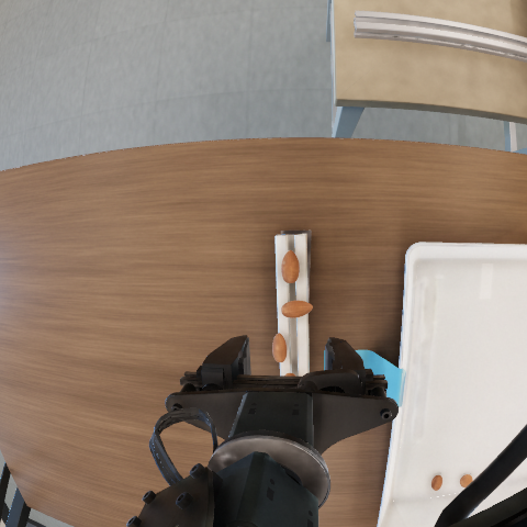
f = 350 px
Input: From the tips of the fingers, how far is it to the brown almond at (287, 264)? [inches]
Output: Around 2.2 inches
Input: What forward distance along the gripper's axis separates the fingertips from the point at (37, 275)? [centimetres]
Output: Around 5.2 centimetres
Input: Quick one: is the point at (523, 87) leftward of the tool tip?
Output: No
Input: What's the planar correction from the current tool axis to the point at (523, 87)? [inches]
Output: Right: 9.5 inches, up: 9.0 inches
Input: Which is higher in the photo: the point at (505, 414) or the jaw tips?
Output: The jaw tips
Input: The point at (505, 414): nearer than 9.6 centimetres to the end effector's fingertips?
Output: No
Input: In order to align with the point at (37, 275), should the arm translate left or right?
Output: Left
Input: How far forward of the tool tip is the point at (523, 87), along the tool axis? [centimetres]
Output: Around 12.6 centimetres
